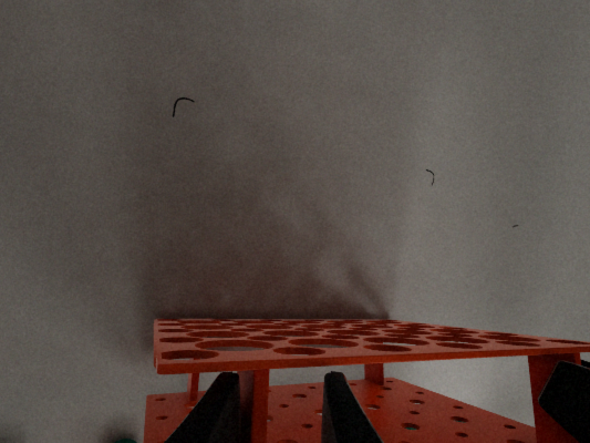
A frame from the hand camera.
- depth of pixel column 264, row 326: 219 millimetres
- camera-to-pixel column 264, row 206 distance: 254 millimetres
- camera depth of pixel column 492, row 2: 278 millimetres
- which farther pixel column 184, row 374 or pixel column 531, row 428: pixel column 184, row 374
- depth of pixel column 498, row 116: 307 millimetres
